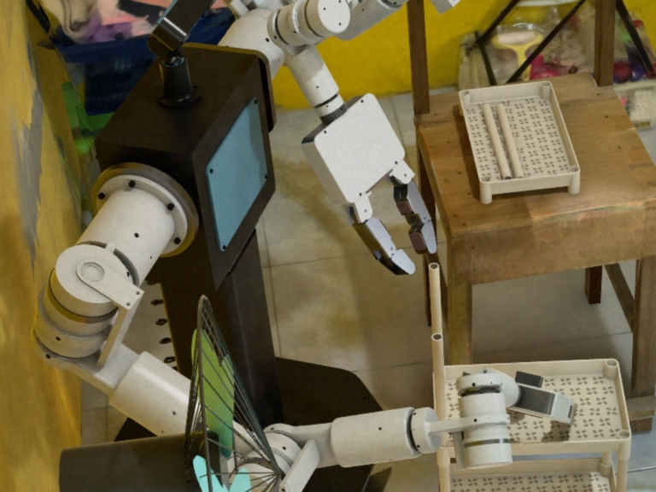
* **farther target (the black stand fan at pixel (90, 467), the beige tube at pixel (437, 301)):** beige tube
* **point (303, 438) depth (meters):** 2.18
* **point (298, 460) depth (meters):** 2.12
* **distance camera to point (124, 237) (meters):** 2.18
* **depth of point (494, 221) (meters):** 2.78
